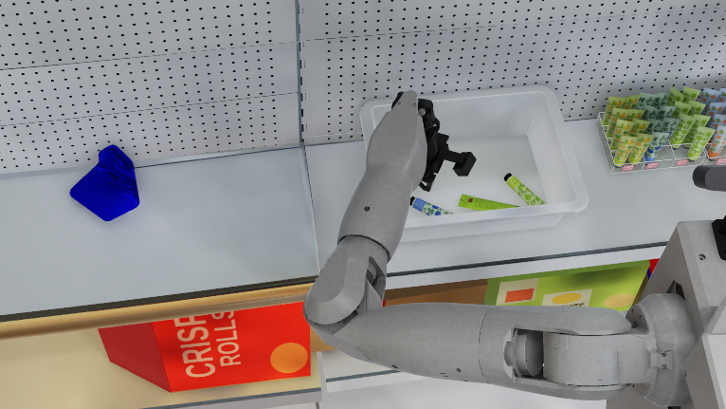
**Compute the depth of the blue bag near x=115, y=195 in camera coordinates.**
7.0 ft

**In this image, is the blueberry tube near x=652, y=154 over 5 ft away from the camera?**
yes

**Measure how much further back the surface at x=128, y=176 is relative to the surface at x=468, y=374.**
2.3 ft

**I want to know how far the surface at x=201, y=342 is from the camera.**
7.4 ft

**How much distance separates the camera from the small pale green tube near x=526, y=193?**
7.2 ft

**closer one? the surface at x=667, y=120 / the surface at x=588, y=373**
the surface at x=588, y=373

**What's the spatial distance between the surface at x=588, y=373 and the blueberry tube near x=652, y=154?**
3.2 ft

